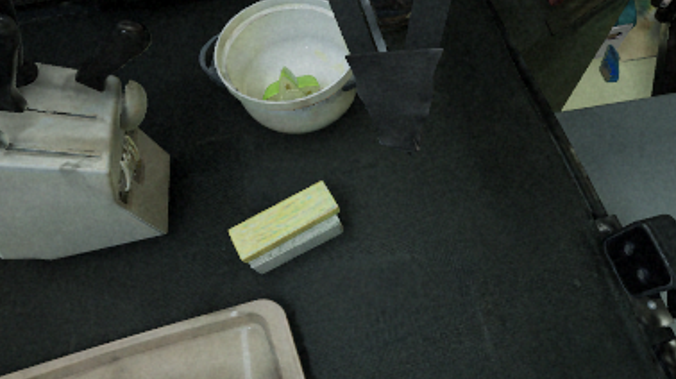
Please tell me the depth of the knife block at pixel column 33, row 211 as seen from the camera.
a. 16.7 centimeters
b. 26.6 centimeters
b
Please tell me the depth of the yellow grey block at pixel column 294, row 249 as seen from the camera.
a. 13.2 centimeters
b. 8.9 centimeters
c. 29.3 centimeters
d. 19.7 centimeters
c
Please tell me the depth of the surface at column 512, row 115 as seen from the camera.
a. 16.8 centimeters
b. 32.8 centimeters
b
Please tell me the depth of the surface at column 290, row 145 as seen from the camera.
a. 74.7 centimeters
b. 35.1 centimeters
c. 24.1 centimeters
d. 51.2 centimeters
b
